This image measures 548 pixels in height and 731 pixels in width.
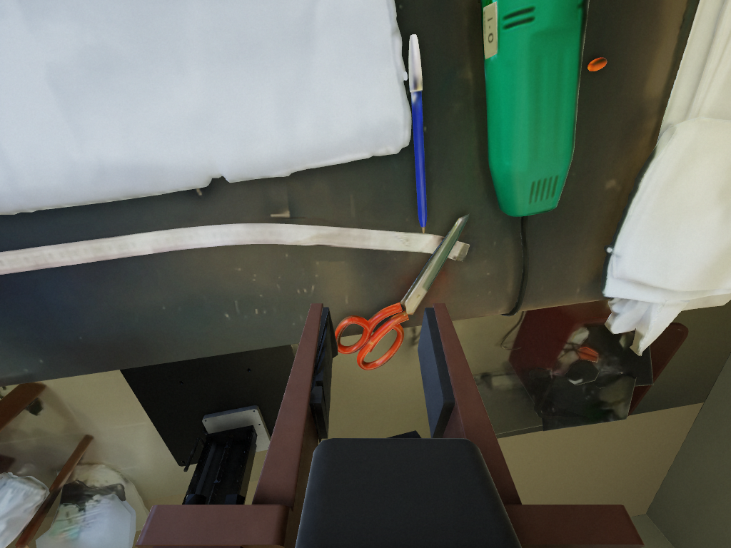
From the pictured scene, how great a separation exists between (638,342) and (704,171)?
177mm

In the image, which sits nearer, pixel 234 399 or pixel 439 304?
pixel 439 304

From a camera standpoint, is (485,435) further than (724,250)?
No

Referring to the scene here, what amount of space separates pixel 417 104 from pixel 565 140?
0.368ft

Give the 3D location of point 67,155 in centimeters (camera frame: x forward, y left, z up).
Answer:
(22.0, 21.1, 8.4)

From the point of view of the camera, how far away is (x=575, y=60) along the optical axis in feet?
0.675

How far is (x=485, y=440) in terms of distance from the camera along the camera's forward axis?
7.5cm

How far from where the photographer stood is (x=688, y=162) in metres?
0.264

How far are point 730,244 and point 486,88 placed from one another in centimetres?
26.9

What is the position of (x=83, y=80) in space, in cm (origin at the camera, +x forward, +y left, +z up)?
(20.4, 18.5, 12.7)

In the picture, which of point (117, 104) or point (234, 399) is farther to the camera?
point (234, 399)

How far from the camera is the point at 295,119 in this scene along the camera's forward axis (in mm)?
228

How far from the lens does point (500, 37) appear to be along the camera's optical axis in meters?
0.205

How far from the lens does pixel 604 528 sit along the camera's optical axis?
5.8 centimetres

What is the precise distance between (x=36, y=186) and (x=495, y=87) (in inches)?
13.45

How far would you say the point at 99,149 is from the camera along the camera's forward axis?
0.221 m

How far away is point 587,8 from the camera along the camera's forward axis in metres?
0.194
